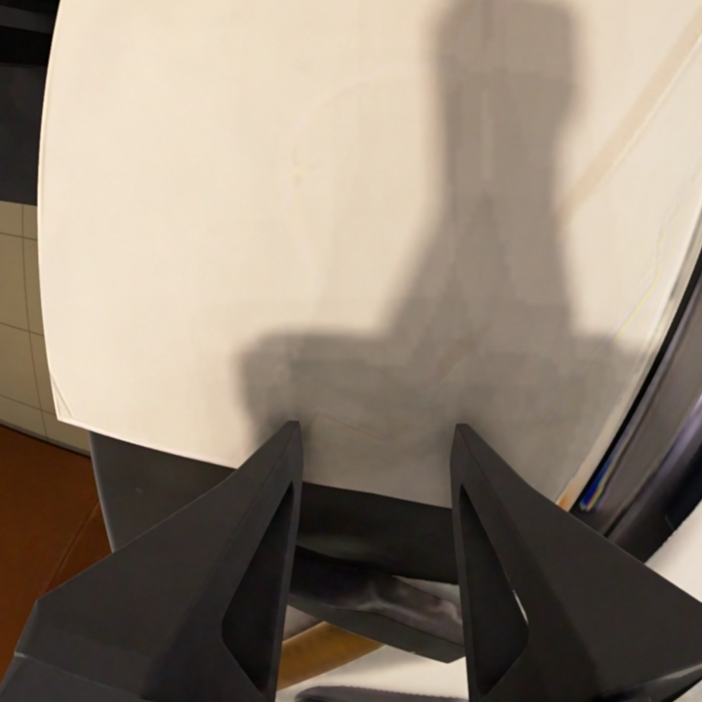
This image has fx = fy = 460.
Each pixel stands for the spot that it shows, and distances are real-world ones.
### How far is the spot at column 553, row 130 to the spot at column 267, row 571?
~4.3 inches

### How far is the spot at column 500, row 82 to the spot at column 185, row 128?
~2.5 inches

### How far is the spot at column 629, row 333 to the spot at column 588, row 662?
~3.4 inches

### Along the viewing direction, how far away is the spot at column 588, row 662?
I'd say 1.4 inches.

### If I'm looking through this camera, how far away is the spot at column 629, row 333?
Roughly 3.9 inches.

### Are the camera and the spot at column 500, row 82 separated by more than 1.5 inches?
yes

